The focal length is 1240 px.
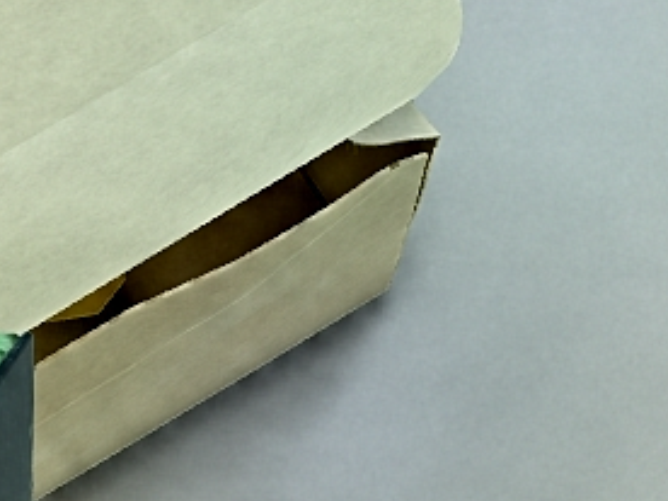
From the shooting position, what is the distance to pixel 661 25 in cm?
34.6

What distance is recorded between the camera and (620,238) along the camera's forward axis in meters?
0.323

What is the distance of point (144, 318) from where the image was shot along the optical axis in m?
0.227

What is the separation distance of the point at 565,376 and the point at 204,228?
9.8cm

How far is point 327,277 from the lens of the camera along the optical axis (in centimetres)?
27.0

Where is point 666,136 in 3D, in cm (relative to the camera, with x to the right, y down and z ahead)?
(8.8, -3.0, 33.4)

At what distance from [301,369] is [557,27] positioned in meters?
0.119

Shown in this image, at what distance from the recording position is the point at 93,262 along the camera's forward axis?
17.6 centimetres

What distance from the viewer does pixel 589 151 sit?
331 mm

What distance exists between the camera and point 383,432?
0.301 meters

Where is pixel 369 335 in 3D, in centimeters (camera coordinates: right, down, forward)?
(0.9, 2.1, 30.9)

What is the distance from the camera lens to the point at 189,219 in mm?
179

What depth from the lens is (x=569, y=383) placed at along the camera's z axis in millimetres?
309

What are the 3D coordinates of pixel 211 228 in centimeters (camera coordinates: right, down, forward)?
(-3.1, -0.6, 31.6)
